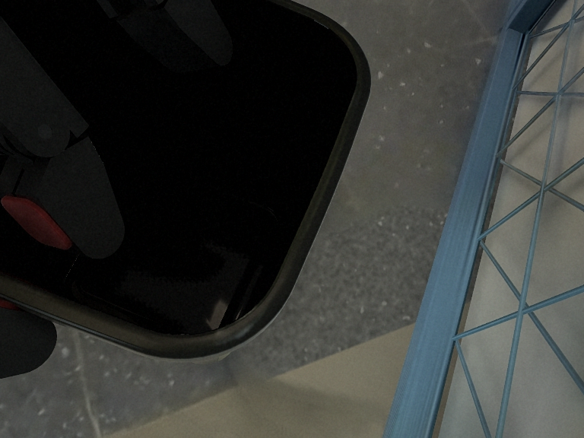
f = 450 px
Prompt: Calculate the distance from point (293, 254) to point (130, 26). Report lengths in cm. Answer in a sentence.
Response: That's roughly 16.2 centimeters.

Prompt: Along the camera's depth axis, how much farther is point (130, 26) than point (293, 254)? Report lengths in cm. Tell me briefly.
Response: 4.7 centimeters behind.

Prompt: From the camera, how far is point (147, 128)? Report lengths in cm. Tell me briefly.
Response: About 43.0 centimeters.

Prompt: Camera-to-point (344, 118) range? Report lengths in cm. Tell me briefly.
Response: 24.6 centimeters.

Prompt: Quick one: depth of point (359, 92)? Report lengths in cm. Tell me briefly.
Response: Around 25.4 centimeters.

